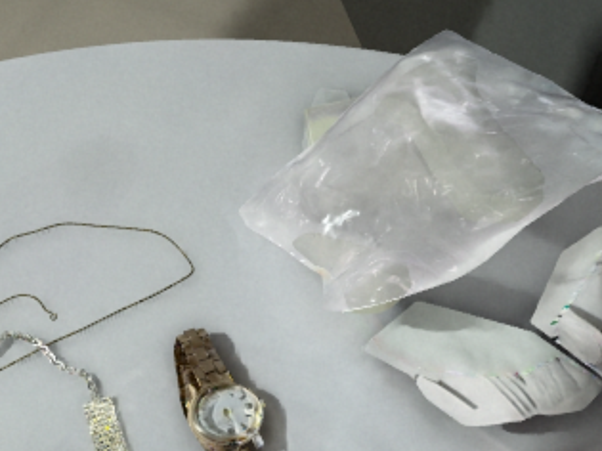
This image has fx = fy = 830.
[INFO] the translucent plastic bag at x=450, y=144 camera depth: 392 mm
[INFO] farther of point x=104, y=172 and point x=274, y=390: point x=104, y=172
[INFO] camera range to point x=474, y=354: 380 mm
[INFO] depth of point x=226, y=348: 404 mm
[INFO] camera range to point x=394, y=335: 393 mm
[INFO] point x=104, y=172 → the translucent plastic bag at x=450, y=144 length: 192 mm
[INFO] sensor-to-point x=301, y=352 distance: 403 mm
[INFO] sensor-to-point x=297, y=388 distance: 393 mm
